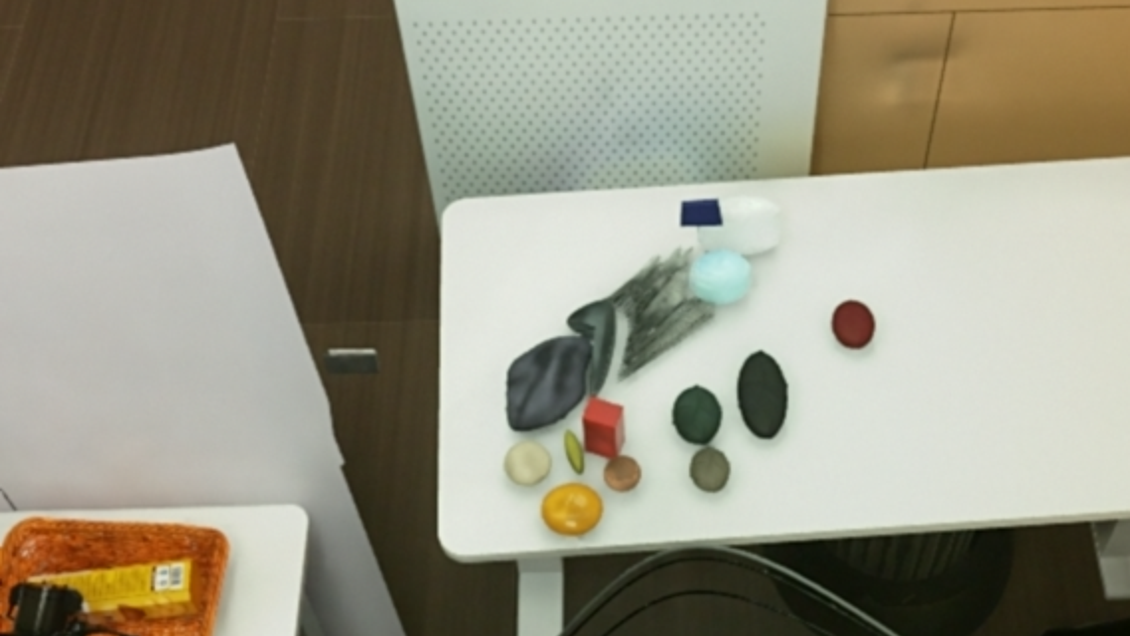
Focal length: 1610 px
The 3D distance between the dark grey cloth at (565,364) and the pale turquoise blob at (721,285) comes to 0.8 ft.
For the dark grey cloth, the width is 0.4 ft.
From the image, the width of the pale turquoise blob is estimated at 0.3 ft.
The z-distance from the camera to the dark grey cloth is 7.4 ft.
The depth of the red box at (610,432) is 7.1 ft.
